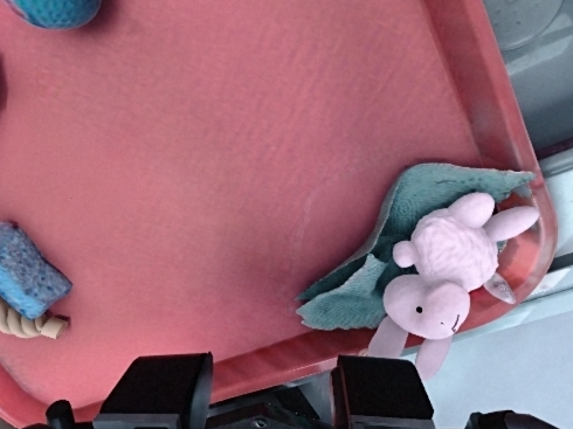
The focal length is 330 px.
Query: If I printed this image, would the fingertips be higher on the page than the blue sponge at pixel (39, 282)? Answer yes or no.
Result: No.
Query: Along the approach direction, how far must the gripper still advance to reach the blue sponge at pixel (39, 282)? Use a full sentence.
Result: Depth-wise, along the approach, the blue sponge at pixel (39, 282) lies in front of the fingers by 0.083 meters.
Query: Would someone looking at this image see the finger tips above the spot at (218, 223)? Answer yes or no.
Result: No.
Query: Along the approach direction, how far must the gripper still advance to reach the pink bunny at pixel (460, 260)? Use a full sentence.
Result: Depth-wise, along the approach, the pink bunny at pixel (460, 260) lies in front of the fingers by 0.027 meters.
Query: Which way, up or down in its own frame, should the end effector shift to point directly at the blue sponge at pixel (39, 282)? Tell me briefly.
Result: Shift down.
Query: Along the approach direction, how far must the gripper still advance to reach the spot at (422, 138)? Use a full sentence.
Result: Depth-wise, along the approach, the spot at (422, 138) lies in front of the fingers by 0.066 meters.
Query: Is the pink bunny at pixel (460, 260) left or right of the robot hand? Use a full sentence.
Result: Compared with the jaws, the pink bunny at pixel (460, 260) is off to the right.
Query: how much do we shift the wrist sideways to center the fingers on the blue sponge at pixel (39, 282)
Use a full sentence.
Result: With respect to the gripper tips, the lateral displacement of the blue sponge at pixel (39, 282) is 0.157 meters left.
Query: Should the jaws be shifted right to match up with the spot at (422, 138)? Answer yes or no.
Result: Yes
